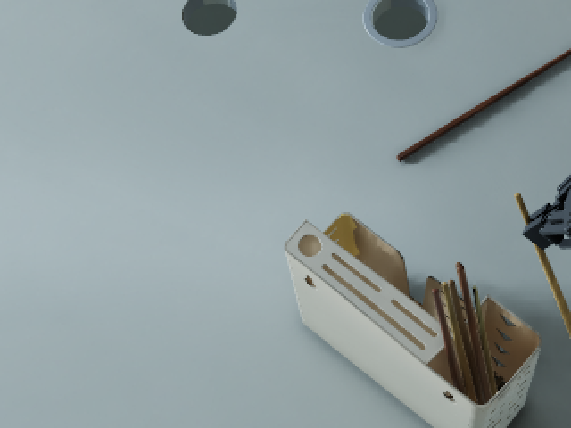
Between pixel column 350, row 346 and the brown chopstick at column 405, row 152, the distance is 22.2 cm.
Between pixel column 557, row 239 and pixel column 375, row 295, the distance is 19.8 cm.
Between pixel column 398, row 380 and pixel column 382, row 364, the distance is 2.0 cm.
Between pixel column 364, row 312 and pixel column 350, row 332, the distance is 7.7 cm.
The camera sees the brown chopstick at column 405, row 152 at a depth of 116.6 cm.
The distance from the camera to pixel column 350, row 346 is 104.2 cm.
